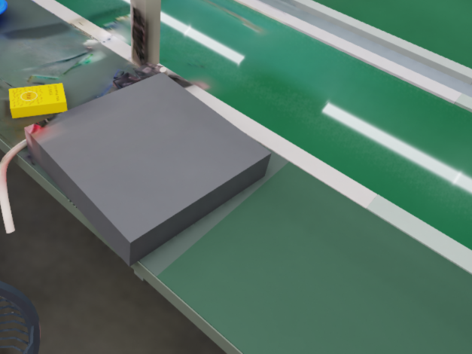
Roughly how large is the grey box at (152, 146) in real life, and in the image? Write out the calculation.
Real size ≈ 26.1 cm
Endpoints: (71, 201), (210, 107)
Apparent size = √((210 - 71)² + (201 - 107)²) = 168 px
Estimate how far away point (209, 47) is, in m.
1.018
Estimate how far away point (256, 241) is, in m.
0.639
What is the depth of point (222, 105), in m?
0.858
